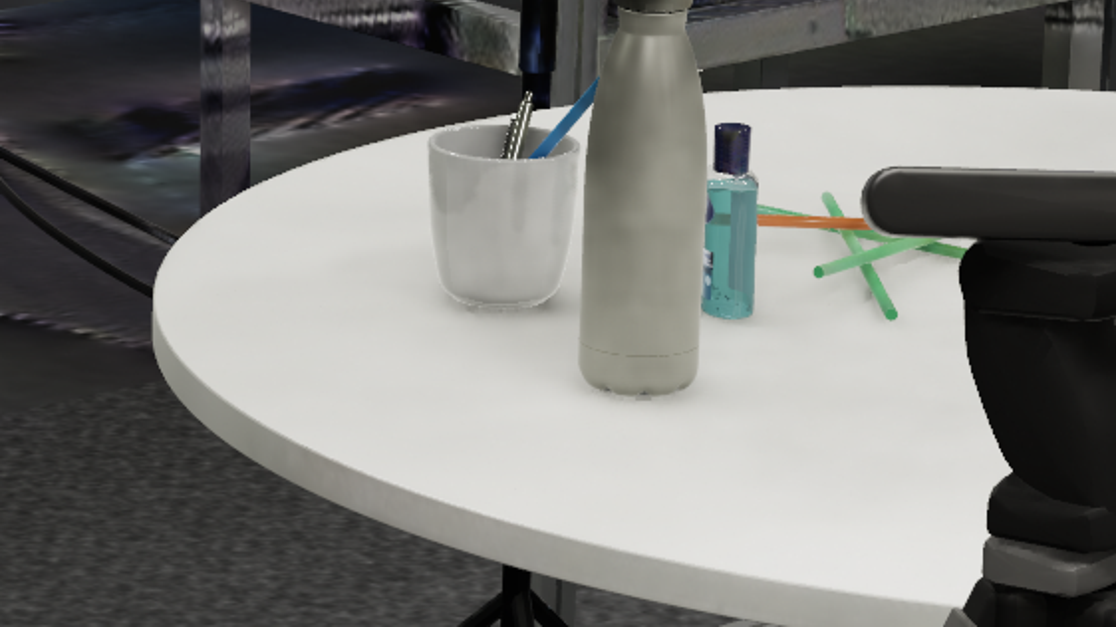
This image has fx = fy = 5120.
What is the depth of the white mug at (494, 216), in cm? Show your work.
Physical size ≈ 8.8 cm
Opposite edges: (428, 212), (573, 221)
Size in pixels = √((573 − 428)² + (221 − 212)²) = 145 px
Depth = focal length × physical size ÷ size in pixels = 5120 × 8.8 ÷ 145 = 310.7 cm
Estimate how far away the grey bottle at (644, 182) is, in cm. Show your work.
Physical size ≈ 22.1 cm
Opposite edges: (637, 394), (651, 12)
Size in pixels = √((651 − 637)² + (394 − 12)²) = 382 px
Depth = focal length × physical size ÷ size in pixels = 5120 × 22.1 ÷ 382 = 296.2 cm
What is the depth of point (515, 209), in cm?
308.2
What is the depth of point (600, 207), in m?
2.919
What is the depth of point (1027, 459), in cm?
218.8
